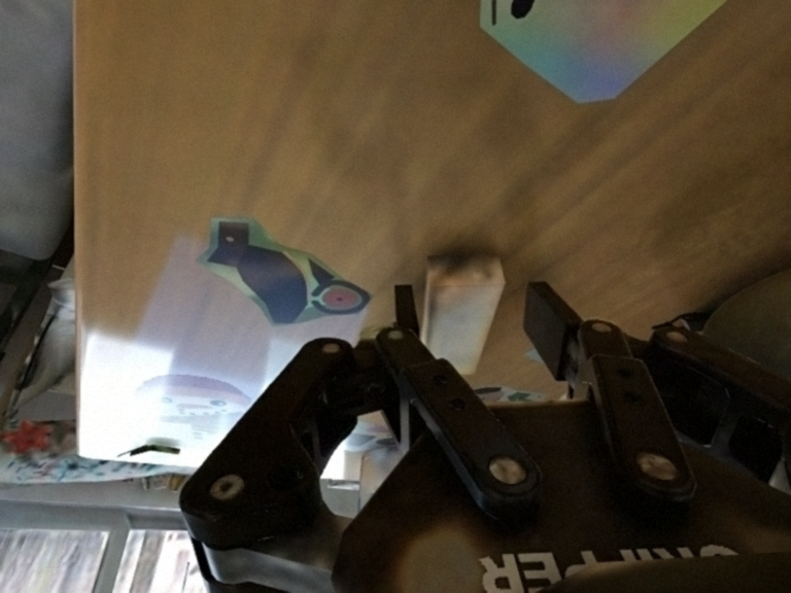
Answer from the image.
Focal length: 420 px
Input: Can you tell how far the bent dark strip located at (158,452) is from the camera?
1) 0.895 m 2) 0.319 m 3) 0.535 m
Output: 2) 0.319 m
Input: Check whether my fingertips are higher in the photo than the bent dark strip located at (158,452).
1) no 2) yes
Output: 2) yes
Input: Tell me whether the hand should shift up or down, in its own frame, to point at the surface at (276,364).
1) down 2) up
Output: 1) down
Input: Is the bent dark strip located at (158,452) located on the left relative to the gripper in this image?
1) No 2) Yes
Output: 2) Yes
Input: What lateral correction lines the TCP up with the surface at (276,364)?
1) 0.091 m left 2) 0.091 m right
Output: 1) 0.091 m left
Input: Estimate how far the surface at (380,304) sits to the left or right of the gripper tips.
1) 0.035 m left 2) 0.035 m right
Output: 1) 0.035 m left
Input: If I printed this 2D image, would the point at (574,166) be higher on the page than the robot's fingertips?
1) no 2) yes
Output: 2) yes
